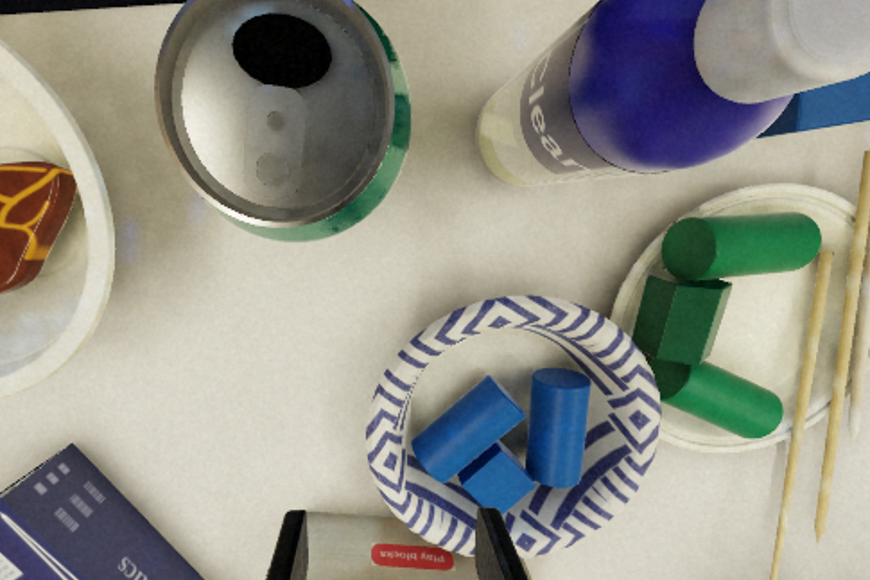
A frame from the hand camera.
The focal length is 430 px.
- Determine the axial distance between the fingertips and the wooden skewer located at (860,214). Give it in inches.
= 3.7
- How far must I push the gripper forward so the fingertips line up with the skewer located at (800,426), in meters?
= 0.094
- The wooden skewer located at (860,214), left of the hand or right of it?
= right
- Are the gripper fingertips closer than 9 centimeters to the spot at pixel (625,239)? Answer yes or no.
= no
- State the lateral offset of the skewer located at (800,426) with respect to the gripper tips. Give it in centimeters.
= 22.7 right
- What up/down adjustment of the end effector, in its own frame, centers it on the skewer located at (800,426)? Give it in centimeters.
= 1.6 down
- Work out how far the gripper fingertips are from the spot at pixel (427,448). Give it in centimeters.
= 9.3
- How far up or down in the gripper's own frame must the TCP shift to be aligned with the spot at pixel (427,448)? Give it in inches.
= 1.0 down
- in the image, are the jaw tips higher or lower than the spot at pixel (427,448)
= lower
